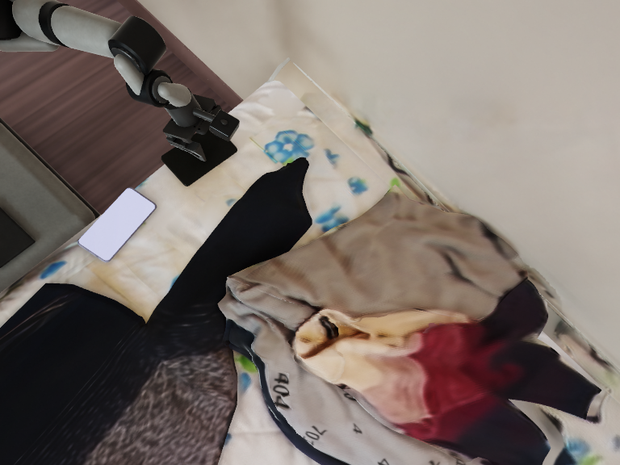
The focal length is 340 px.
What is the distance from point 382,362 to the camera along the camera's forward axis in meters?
0.673

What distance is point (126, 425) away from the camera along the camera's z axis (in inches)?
24.45

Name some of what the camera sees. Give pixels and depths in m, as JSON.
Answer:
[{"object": "grey-brown sweater", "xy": [467, 259], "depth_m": 0.801}]

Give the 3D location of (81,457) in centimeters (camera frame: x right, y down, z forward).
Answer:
(-39.6, 39.1, 59.5)

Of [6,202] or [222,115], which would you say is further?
[6,202]

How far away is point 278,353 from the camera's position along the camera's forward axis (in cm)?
65.2

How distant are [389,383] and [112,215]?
649 millimetres

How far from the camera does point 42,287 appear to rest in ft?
2.098

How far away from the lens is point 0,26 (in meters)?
0.559

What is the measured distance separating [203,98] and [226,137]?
4.65 inches

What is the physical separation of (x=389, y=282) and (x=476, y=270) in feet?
0.753

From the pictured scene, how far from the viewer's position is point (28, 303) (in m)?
0.628

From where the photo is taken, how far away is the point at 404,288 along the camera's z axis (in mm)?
737

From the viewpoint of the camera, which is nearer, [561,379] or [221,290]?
[221,290]

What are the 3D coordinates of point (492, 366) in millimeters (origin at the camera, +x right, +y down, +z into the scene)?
(401, 296, 754)

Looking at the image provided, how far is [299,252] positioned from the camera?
733 mm

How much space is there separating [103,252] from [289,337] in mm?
403

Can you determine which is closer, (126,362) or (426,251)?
(126,362)
